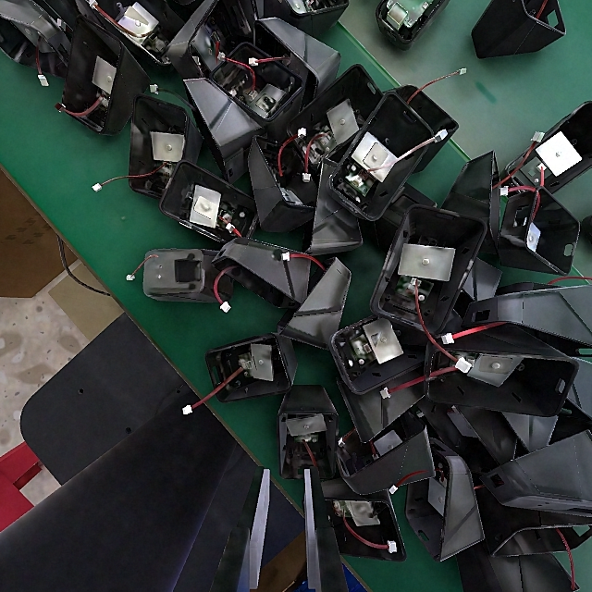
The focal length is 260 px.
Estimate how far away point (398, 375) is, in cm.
16.6
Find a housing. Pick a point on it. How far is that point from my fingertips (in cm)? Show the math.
Where the fingertips would meet: pixel (286, 483), depth ≈ 15.1 cm
Housing: pixel (303, 415), depth ≈ 19.3 cm
Ahead = object depth − fingertip depth = 19.3 − 15.1 = 4.2 cm
Right of the fingertips ≈ 1.1 cm
Down from the fingertips ≈ -2.0 cm
Straight-line distance = √(ahead² + right² + down²) = √(4.2² + 1.1² + (-2.0)²) = 4.8 cm
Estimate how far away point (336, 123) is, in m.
0.20
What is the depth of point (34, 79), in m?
0.23
